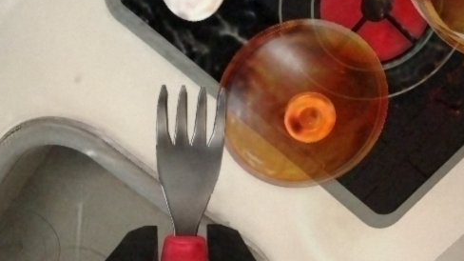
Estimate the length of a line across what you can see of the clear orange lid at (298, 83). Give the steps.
Real size ≈ 8.4 cm
Opposite edges: (284, 22), (321, 183)
Apparent size = √((321 - 284)² + (183 - 22)²) = 165 px
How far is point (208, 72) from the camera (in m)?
0.24
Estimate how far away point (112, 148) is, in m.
0.26
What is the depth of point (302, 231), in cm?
28.0
